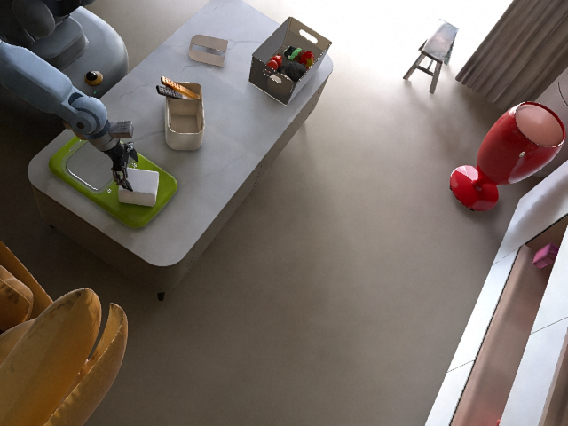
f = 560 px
Query: How far off is the orange remote control at 191,94 from the beige divided storage box at 186,117, in meters? Return JSON.
Result: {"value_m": 0.09}
Query: Range to the smoky grey storage box at 280,92, in meters? Return JSON.
Result: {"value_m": 2.06}
Query: What is the distance between the slotted plate at 217,60 and the smoky grey storage box at 280,92, measured point to point, in meters? Return JSON.
Result: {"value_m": 0.28}
Query: Depth reading at pixel 97,214, in meters? Return JSON.
Result: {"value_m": 1.73}
